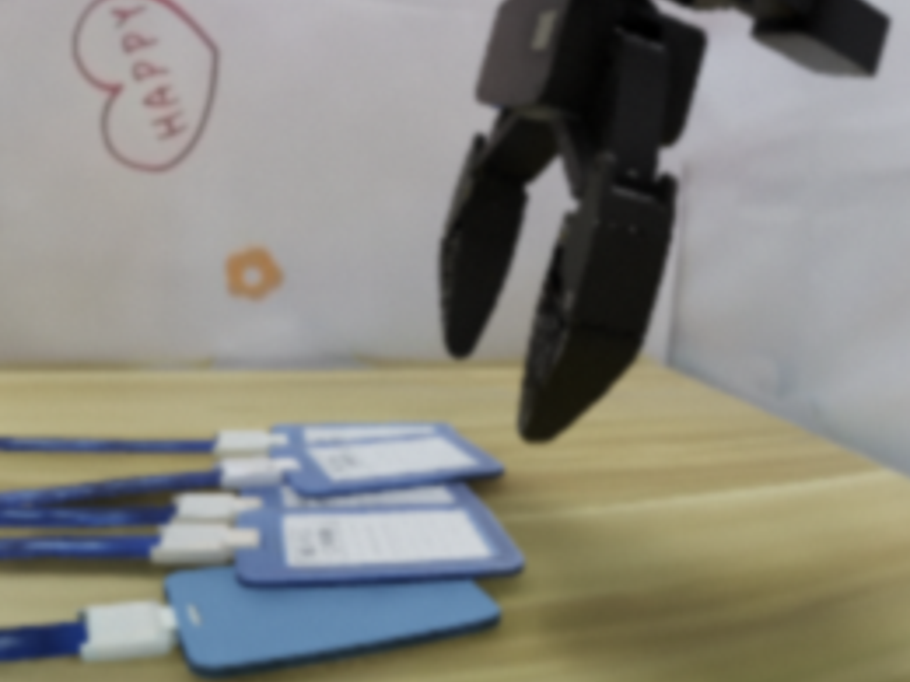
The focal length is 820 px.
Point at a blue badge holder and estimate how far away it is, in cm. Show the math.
Pixel: (432, 550)
Edge pixels: (235, 549), (510, 540)
Apparent size = sqrt((510 - 235)**2 + (549 - 540)**2) = 275 px
Real size ~ 10.9 cm
Distance = focal length * real size / apparent size = 820 * 10.9 / 275 = 32.5 cm
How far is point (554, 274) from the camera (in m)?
0.252
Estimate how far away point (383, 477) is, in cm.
38.6
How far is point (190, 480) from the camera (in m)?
0.367
